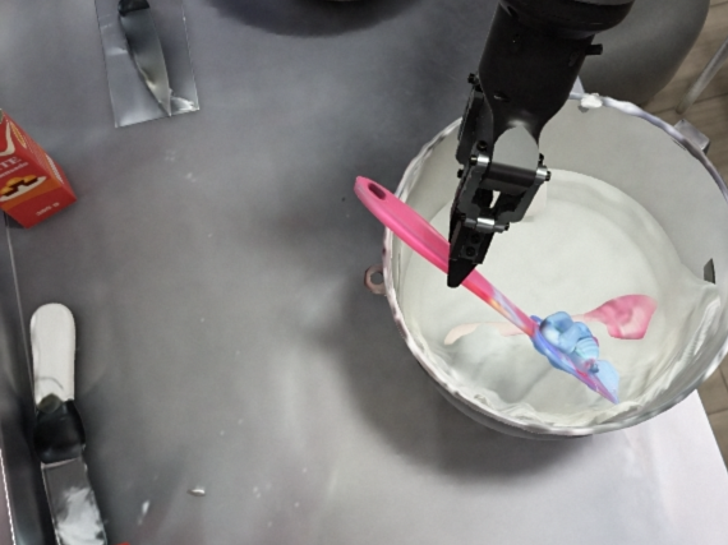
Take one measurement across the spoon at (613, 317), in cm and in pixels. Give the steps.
Actual size ≈ 3.2 cm
Edges: (613, 298), (613, 336)
Apparent size = 336 − 298 = 38 px
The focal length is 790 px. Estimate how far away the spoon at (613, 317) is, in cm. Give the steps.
Depth = focal length × actual size / apparent size = 790 × 3.2 / 38 = 66.5 cm
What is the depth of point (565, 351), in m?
0.54
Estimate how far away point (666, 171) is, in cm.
59.5
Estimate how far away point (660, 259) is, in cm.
65.5
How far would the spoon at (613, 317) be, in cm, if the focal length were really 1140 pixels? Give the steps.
Depth = focal length × actual size / apparent size = 1140 × 3.2 / 38 = 96.0 cm
